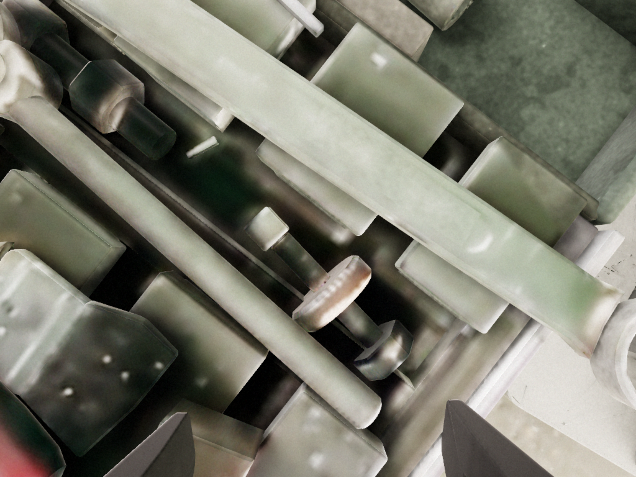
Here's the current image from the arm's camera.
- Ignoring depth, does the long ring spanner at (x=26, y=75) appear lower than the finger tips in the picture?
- No
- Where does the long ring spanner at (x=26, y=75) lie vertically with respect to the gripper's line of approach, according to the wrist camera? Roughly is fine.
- Up 0.07 m
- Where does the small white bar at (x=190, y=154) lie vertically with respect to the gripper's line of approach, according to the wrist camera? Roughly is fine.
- Up 0.03 m
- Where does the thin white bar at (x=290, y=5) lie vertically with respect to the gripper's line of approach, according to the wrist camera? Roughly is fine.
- Up 0.09 m
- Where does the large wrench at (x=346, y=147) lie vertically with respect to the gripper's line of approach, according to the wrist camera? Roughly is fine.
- Up 0.05 m
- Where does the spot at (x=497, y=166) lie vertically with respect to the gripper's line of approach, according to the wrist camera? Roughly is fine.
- Up 0.04 m
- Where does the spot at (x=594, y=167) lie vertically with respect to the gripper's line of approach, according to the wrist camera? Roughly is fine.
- Up 0.03 m
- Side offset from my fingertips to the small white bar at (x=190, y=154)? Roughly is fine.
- Left 0.05 m
